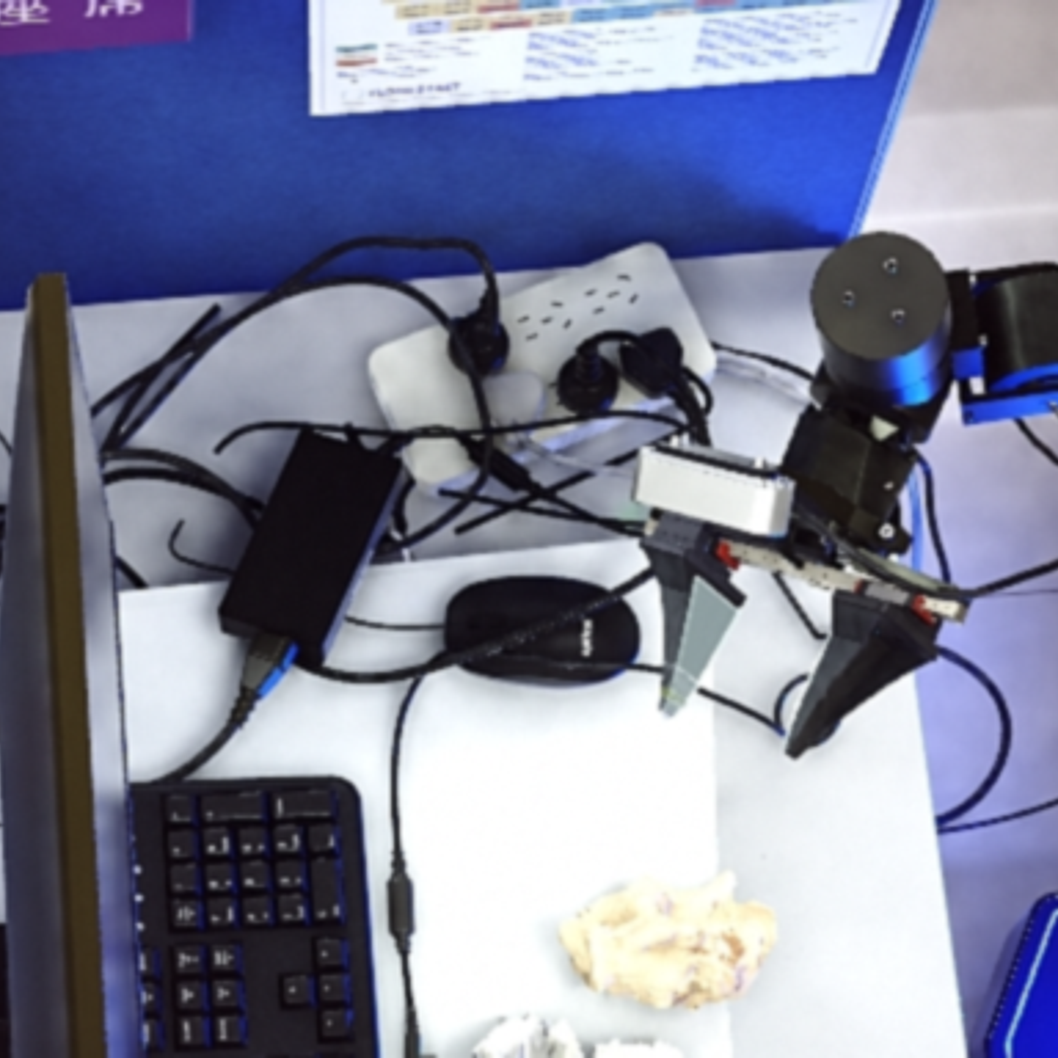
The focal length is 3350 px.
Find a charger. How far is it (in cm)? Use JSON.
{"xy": [271, 582], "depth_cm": 184.7}
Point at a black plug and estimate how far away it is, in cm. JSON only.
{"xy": [577, 387], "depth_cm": 192.4}
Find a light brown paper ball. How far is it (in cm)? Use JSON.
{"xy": [651, 962], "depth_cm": 176.6}
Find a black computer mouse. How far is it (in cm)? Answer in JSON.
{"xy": [497, 618], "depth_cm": 183.8}
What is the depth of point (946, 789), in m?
2.66
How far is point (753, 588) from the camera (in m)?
1.94
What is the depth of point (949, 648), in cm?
269.7
